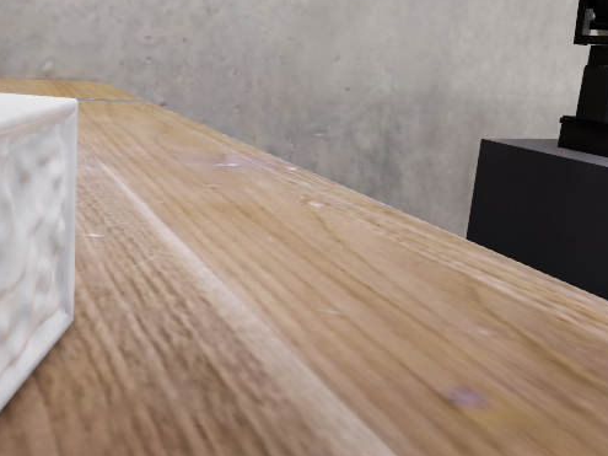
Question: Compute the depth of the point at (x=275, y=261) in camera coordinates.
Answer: 21.5cm

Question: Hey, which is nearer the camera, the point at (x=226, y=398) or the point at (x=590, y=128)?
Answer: the point at (x=226, y=398)

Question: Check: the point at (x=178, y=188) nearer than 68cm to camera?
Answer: yes

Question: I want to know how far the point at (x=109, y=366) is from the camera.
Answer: 13.7cm

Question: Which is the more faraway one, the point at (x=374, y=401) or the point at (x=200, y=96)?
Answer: the point at (x=200, y=96)

